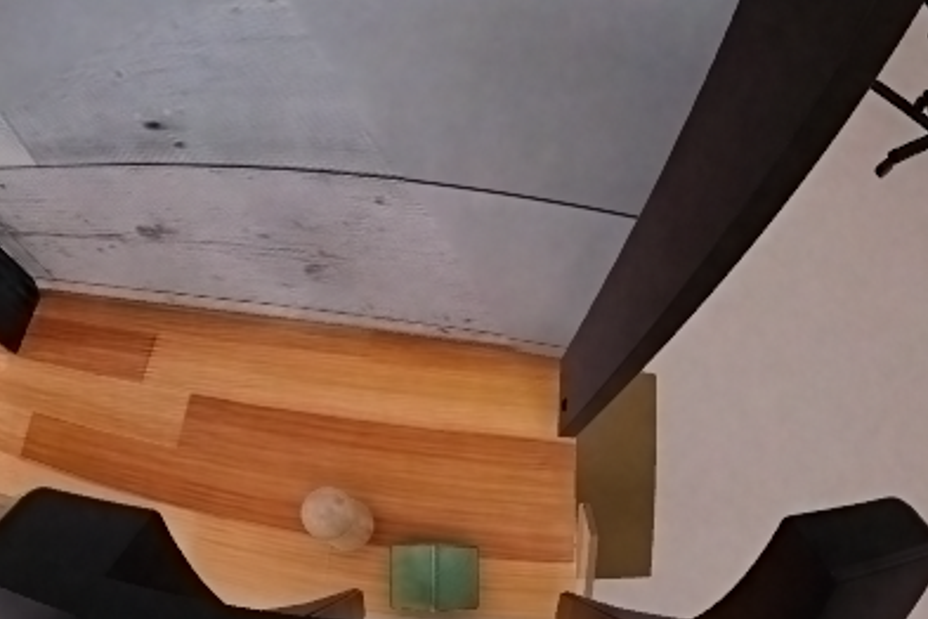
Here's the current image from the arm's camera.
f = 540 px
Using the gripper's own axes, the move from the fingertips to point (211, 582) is 12 cm left, 7 cm down and 5 cm forward.
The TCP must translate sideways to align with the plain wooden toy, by 5 cm left.
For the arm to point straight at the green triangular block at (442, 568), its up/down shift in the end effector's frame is 5 cm down.
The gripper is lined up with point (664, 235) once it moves 5 cm right and 10 cm up.
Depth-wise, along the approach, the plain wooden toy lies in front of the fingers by 4 cm.
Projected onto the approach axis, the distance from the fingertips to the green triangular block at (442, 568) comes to 6 cm.
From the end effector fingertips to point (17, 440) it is 27 cm.
